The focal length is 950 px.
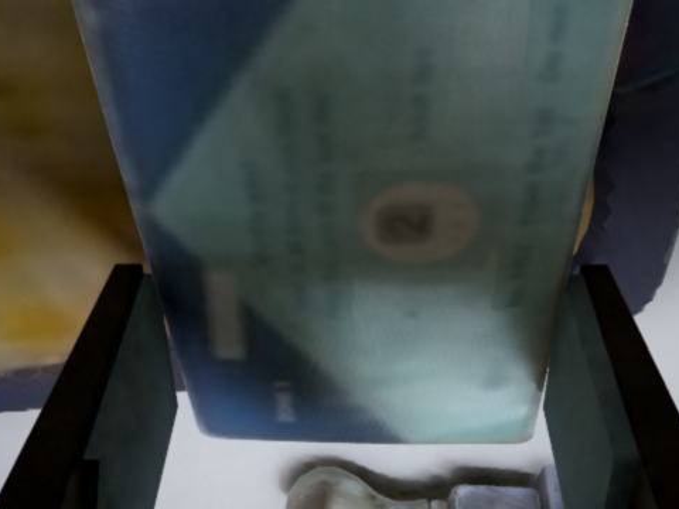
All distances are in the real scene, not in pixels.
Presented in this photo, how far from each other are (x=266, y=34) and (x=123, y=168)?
0.097 feet

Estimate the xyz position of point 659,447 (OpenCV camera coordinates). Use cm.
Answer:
(3.9, 2.3, 11.3)

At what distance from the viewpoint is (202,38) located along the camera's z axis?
11.1cm

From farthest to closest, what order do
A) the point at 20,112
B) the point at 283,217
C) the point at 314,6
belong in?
1. the point at 20,112
2. the point at 283,217
3. the point at 314,6

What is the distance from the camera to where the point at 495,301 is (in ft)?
0.48

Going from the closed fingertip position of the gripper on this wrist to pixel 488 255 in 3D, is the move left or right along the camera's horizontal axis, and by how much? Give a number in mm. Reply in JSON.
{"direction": "right", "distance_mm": 18}

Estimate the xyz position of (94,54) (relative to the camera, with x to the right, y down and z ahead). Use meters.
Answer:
(-0.029, -0.024, 0.113)

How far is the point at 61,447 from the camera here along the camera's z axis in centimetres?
11.5

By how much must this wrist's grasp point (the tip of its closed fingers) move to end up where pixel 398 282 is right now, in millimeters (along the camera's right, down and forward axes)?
(5, -10, -11)

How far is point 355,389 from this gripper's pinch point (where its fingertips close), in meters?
0.01

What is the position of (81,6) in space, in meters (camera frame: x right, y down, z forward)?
(-0.029, -0.028, 0.109)

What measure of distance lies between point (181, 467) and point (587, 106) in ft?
0.56

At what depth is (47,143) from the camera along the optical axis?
0.16 metres

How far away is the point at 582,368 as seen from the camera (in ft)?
0.43

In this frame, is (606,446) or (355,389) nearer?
(606,446)

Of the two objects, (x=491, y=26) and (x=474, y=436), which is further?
(x=474, y=436)

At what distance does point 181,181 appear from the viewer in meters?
0.13

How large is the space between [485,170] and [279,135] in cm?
2.8

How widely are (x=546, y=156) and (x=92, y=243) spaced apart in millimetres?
93

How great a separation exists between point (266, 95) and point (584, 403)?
6.0cm

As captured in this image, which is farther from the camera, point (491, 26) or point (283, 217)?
point (283, 217)

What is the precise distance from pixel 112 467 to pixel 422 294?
0.170ft

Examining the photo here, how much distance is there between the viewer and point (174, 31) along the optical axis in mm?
111

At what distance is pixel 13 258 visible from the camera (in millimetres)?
182

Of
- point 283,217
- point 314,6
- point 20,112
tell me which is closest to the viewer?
point 314,6

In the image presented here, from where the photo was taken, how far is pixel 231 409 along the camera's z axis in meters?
0.17

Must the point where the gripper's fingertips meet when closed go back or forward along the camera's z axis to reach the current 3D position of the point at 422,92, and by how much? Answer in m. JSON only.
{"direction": "back", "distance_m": 0.038}
